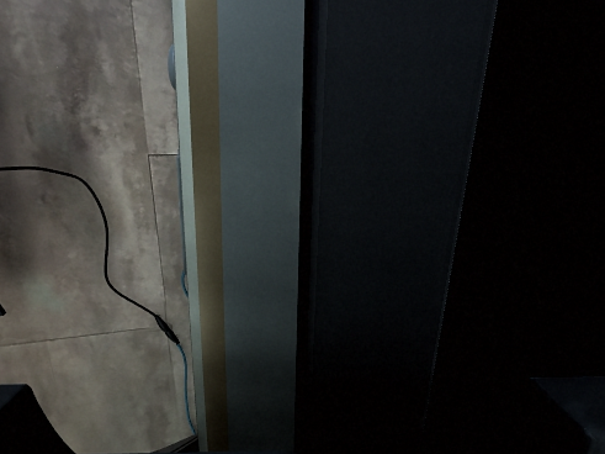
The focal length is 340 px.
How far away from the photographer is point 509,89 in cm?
77.4

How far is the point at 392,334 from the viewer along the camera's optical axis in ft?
0.219

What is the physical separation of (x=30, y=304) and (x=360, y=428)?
1020 mm

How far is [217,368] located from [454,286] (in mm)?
891

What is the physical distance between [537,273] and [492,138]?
0.328 m

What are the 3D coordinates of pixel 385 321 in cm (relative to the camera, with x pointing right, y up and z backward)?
(1.6, -1.8, -6.5)

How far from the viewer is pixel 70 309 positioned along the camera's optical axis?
85.0cm

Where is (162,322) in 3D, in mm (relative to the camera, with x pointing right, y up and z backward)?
(-375, -255, -908)

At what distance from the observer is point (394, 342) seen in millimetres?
67

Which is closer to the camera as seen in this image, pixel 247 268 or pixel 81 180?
pixel 247 268

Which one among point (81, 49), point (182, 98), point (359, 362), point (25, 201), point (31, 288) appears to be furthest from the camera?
point (31, 288)

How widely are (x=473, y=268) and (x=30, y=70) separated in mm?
1122

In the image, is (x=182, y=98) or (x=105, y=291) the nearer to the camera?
(x=182, y=98)

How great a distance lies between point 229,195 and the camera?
0.052m

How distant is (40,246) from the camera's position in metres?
0.786

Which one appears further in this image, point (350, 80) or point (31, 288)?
point (31, 288)

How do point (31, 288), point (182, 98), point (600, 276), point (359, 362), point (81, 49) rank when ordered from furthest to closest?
1. point (31, 288)
2. point (81, 49)
3. point (600, 276)
4. point (359, 362)
5. point (182, 98)

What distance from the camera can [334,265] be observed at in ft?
0.199

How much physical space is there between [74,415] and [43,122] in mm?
785

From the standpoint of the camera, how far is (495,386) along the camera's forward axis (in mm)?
545

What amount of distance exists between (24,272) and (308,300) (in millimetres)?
991

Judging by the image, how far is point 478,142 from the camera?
0.856 metres

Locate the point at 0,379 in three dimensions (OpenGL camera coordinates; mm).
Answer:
(-772, -389, -863)
